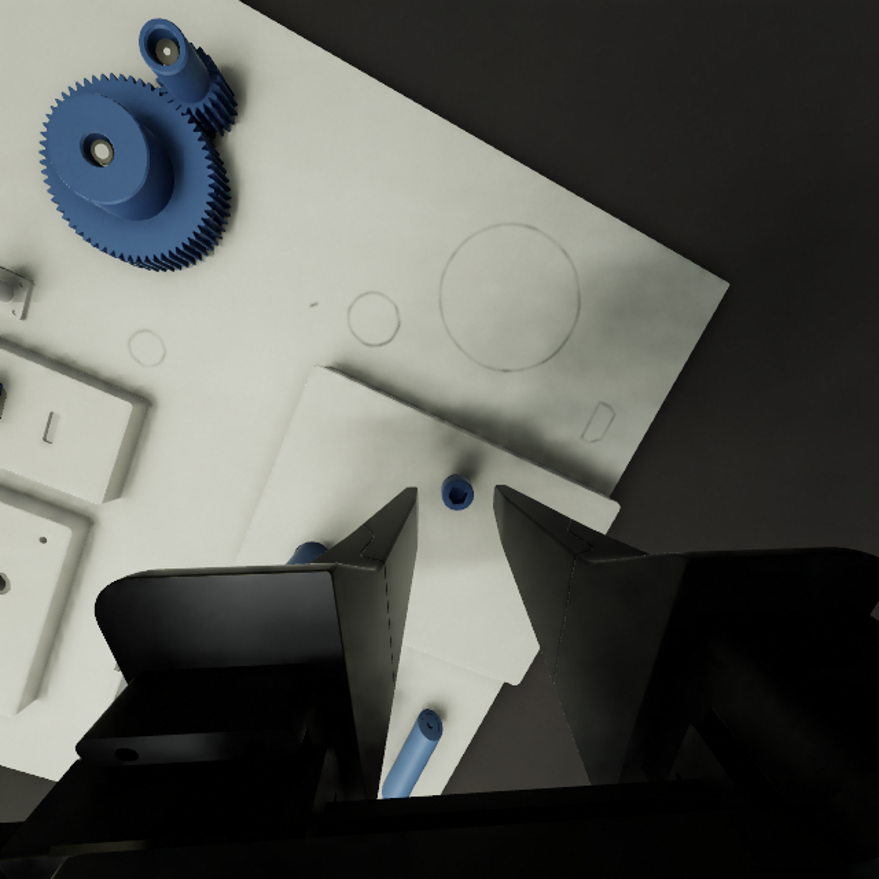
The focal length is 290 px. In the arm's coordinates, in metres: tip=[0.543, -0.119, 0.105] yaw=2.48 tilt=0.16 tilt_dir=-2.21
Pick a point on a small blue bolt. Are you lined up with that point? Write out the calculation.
Small blue bolt: pixel (456, 493)
Spot straight below the gripper: (453, 491)
Error right in the image ≈ 0.001 m
Error up in the image ≈ -0.002 m
Image right, in the arm's axes = (cos(yaw), sin(yaw)) = (cos(2.48), sin(2.48)) = (-0.789, 0.614)
Image up, in the arm's axes = (-sin(yaw), cos(yaw)) = (-0.614, -0.789)
Move = error right × image right + error up × image up = 0.001 × (-0.789, 0.614) + (-0.002) × (-0.614, -0.789) = (0.000, 0.002) m
Goal = tip + move = (0.543, -0.119) + (0.000, 0.002) = (0.543, -0.117) m
Length of the move = √(0.000² + 0.002²) = 0.002 m
Lined up (within 0.02 m)? 0.002 < 0.02, so yes
